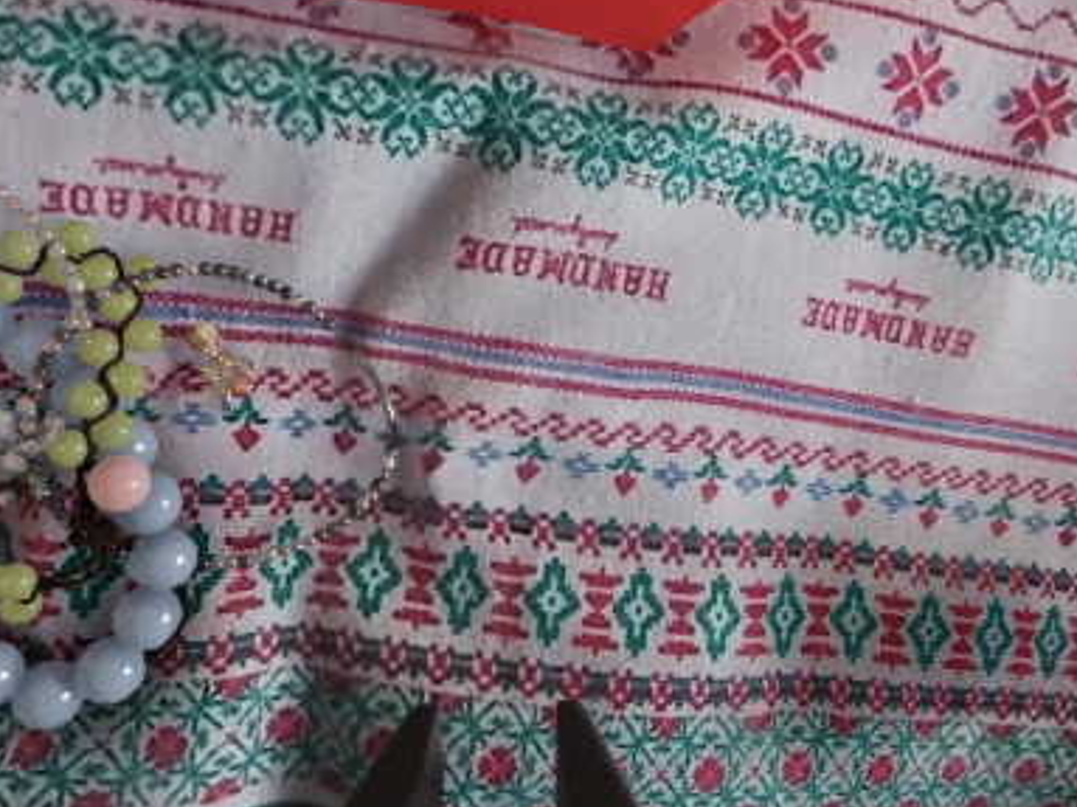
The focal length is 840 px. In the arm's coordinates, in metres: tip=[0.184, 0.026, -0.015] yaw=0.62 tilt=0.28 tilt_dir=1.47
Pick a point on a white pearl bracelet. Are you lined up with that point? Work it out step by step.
White pearl bracelet: at (43, 234)
Going straight down, the gripper lands at: (443, 526)
Error right in the image ≈ -0.067 m
Error up in the image ≈ 0.060 m
Image right, in the arm's axes = (cos(yaw), sin(yaw)) = (cos(0.62), sin(0.62)) = (0.814, 0.581)
Image up, in the arm's axes = (-sin(yaw), cos(yaw)) = (-0.581, 0.814)
Move = error right × image right + error up × image up = -0.067 × (0.814, 0.581) + 0.060 × (-0.581, 0.814) = (-0.089, 0.010) m
Goal = tip + move = (0.184, 0.026) + (-0.089, 0.010) = (0.095, 0.036) m
Length of the move = √((-0.089)² + 0.010²) = 0.090 m
Lined up (within 0.02 m)? 0.090 ≥ 0.02, so no
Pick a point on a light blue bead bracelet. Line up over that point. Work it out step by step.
Light blue bead bracelet: at (122, 673)
Going straight down, the gripper lands at: (443, 526)
Error right in the image ≈ -0.059 m
Error up in the image ≈ -0.017 m
Image right, in the arm's axes = (cos(yaw), sin(yaw)) = (cos(0.62), sin(0.62)) = (0.814, 0.581)
Image up, in the arm's axes = (-sin(yaw), cos(yaw)) = (-0.581, 0.814)
Move = error right × image right + error up × image up = -0.059 × (0.814, 0.581) + (-0.017) × (-0.581, 0.814) = (-0.038, -0.048) m
Goal = tip + move = (0.184, 0.026) + (-0.038, -0.048) = (0.146, -0.022) m
Length of the move = √((-0.038)² + (-0.048)²) = 0.061 m
Already lined up (within 0.02 m)? 0.061 ≥ 0.02, so no
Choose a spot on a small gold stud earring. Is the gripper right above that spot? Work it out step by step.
Small gold stud earring: at (203, 330)
Going straight down, the gripper lands at: (443, 526)
Error right in the image ≈ -0.042 m
Error up in the image ≈ 0.042 m
Image right, in the arm's axes = (cos(yaw), sin(yaw)) = (cos(0.62), sin(0.62)) = (0.814, 0.581)
Image up, in the arm's axes = (-sin(yaw), cos(yaw)) = (-0.581, 0.814)
Move = error right × image right + error up × image up = -0.042 × (0.814, 0.581) + 0.042 × (-0.581, 0.814) = (-0.059, 0.010) m
Goal = tip + move = (0.184, 0.026) + (-0.059, 0.010) = (0.125, 0.036) m
Length of the move = √((-0.059)² + 0.010²) = 0.060 m
Lined up (within 0.02 m)? 0.060 ≥ 0.02, so no
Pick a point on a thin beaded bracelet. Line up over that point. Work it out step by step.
Thin beaded bracelet: at (9, 440)
Going straight down, the gripper lands at: (443, 526)
Error right in the image ≈ -0.074 m
Error up in the image ≈ 0.025 m
Image right, in the arm's axes = (cos(yaw), sin(yaw)) = (cos(0.62), sin(0.62)) = (0.814, 0.581)
Image up, in the arm's axes = (-sin(yaw), cos(yaw)) = (-0.581, 0.814)
Move = error right × image right + error up × image up = -0.074 × (0.814, 0.581) + 0.025 × (-0.581, 0.814) = (-0.075, -0.023) m
Goal = tip + move = (0.184, 0.026) + (-0.075, -0.023) = (0.109, 0.003) m
Length of the move = √((-0.075)² + (-0.023)²) = 0.078 m
Already lined up (within 0.02 m)? 0.078 ≥ 0.02, so no
